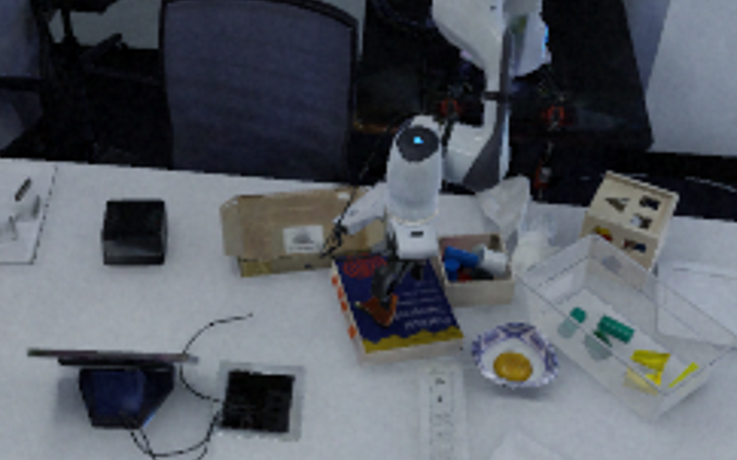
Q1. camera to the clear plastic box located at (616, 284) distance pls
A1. 208 centimeters

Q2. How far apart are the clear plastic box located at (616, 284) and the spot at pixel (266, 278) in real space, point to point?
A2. 66 centimeters

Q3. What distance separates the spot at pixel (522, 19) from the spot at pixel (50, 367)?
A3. 114 centimeters

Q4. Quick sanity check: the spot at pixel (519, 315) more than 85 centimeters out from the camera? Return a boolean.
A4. true

